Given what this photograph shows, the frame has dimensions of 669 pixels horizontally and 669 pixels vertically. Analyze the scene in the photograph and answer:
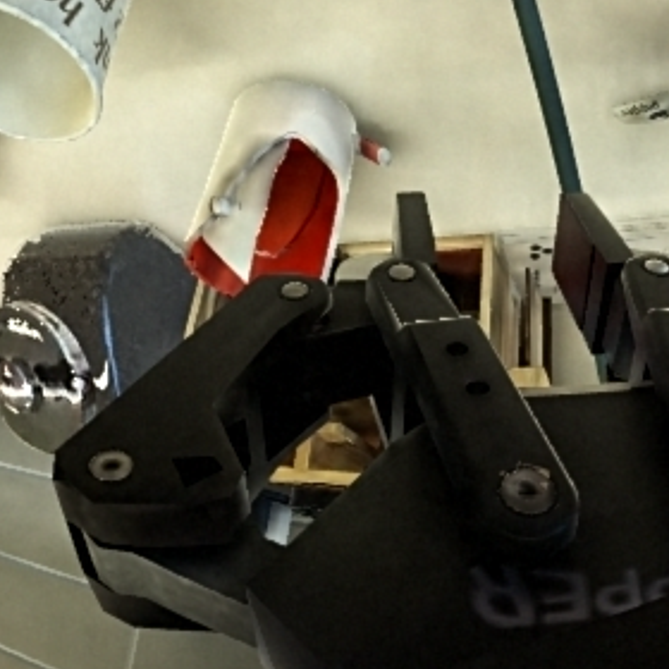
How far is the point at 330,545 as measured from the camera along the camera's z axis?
0.081 metres

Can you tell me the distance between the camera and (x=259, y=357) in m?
0.108

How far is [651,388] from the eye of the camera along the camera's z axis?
101 mm

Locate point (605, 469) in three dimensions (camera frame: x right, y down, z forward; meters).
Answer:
(0.033, 0.018, 0.086)

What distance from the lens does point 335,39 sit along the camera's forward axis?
0.369 meters

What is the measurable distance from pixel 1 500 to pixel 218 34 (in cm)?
64.1

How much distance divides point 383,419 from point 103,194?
1.655 ft

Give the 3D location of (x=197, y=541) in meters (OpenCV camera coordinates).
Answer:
(-0.016, 0.025, 0.085)

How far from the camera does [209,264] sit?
0.427m

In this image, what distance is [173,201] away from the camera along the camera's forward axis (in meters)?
0.565

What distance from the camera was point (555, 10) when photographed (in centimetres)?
32.4

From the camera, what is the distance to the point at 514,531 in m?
0.072

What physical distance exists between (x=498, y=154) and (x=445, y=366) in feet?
1.237

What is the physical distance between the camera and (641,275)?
0.121 metres

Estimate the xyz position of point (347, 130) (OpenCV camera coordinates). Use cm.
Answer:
(0.8, -11.9, 41.4)
